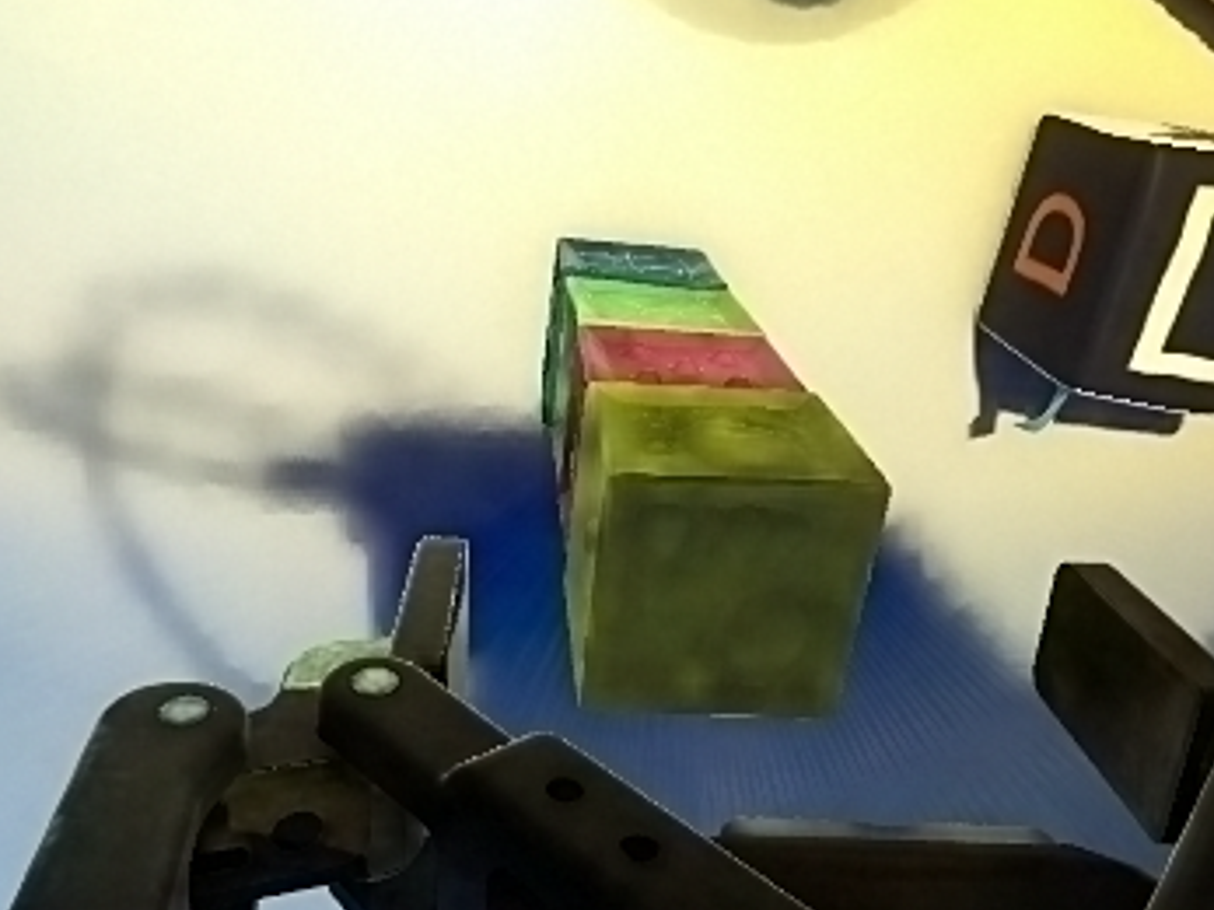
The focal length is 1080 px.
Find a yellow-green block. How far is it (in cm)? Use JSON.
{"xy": [743, 554], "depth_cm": 21.0}
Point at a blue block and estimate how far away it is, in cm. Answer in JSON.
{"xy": [648, 264], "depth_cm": 37.9}
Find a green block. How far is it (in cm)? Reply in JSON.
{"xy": [701, 316], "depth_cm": 31.9}
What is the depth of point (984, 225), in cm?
39.3
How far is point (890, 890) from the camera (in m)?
0.090
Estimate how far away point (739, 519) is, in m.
0.208
